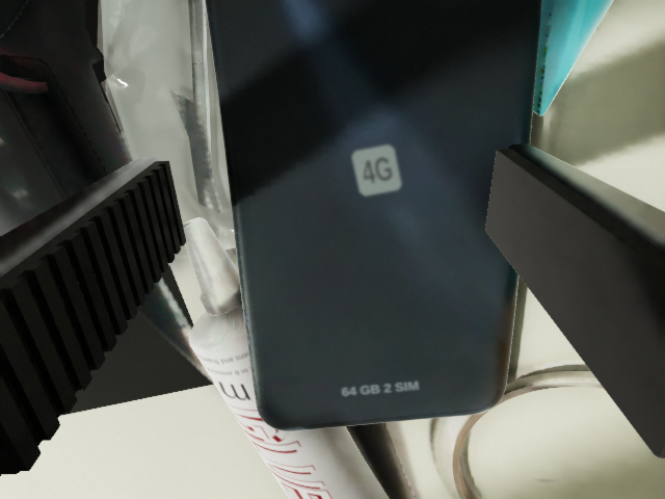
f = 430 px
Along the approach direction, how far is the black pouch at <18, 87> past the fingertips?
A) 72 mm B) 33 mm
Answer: B)
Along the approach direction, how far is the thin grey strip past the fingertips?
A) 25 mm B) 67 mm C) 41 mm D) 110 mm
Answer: C)
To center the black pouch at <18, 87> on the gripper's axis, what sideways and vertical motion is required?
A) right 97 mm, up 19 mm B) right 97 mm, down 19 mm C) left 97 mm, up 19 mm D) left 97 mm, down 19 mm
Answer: C)
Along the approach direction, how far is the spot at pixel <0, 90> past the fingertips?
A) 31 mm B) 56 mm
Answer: B)
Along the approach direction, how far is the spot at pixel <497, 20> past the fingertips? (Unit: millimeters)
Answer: 6 mm.
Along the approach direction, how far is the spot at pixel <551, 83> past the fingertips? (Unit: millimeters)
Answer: 8 mm.
